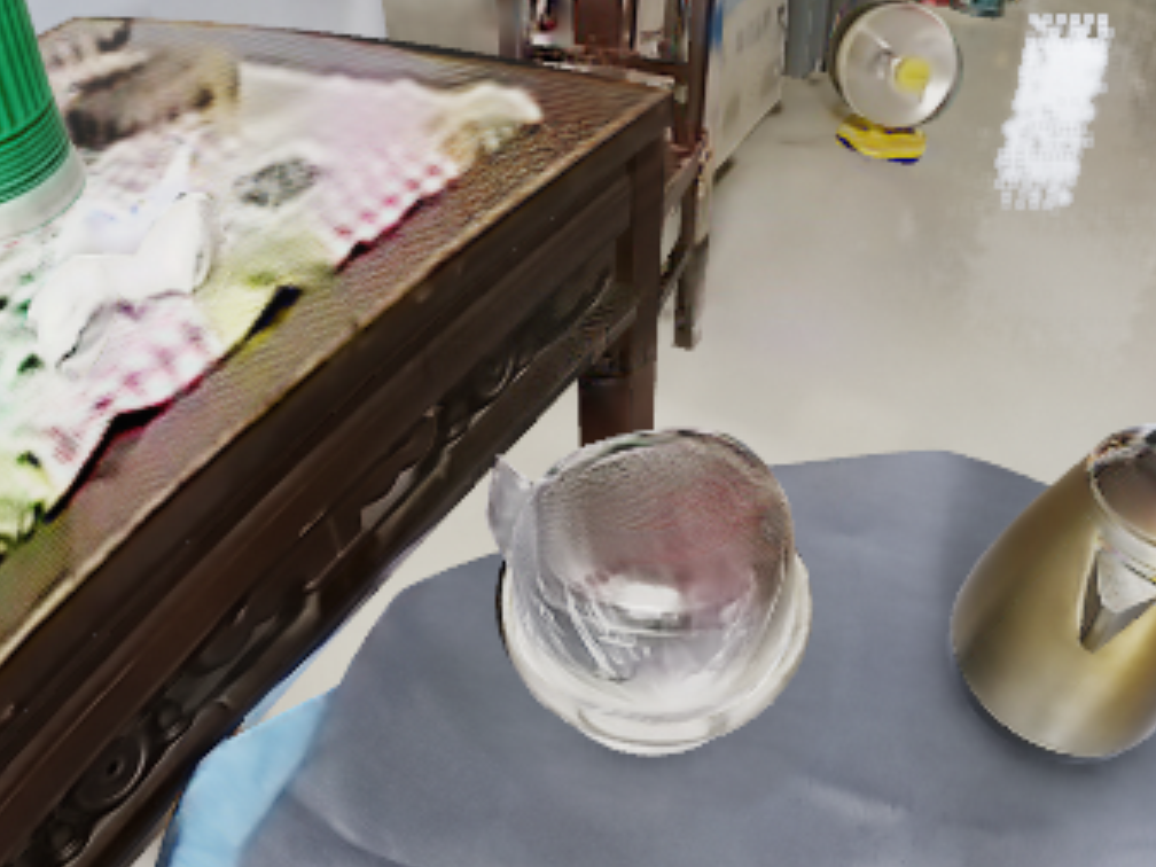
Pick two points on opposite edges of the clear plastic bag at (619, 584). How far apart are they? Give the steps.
Real size ≈ 15.5 cm
Edges: (513, 605), (794, 551)
Apparent size = √((794 − 513)² + (605 − 551)²) = 286 px
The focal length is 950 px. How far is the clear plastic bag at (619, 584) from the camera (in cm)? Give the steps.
Depth = focal length × real size / apparent size = 950 × 15.5 / 286 = 51.5 cm
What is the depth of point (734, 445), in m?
0.543
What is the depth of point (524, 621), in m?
0.511
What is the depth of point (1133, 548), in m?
0.442
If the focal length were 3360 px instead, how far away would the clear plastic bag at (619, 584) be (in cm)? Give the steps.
Depth = focal length × real size / apparent size = 3360 × 15.5 / 286 = 182.1 cm
